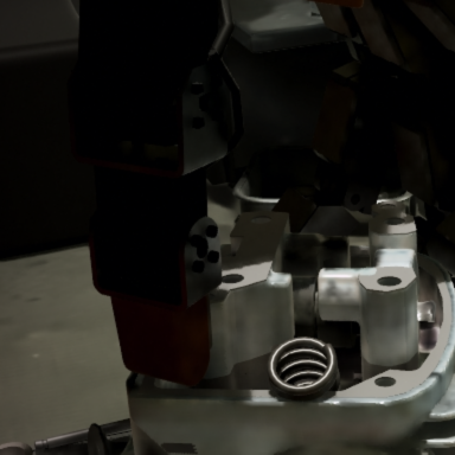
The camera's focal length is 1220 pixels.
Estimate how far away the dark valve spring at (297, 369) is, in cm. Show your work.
True size ≈ 2.3 cm
Opposite edges: (267, 375), (337, 362)
Size in pixels = √((337 - 267)² + (375 - 362)²) = 71 px
Distance from the camera = focal length · true size / size in pixels = 1220 · 2.3 / 71 = 39.5 cm
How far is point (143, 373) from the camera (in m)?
0.397
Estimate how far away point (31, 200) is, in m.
1.532
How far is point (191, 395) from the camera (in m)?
0.397
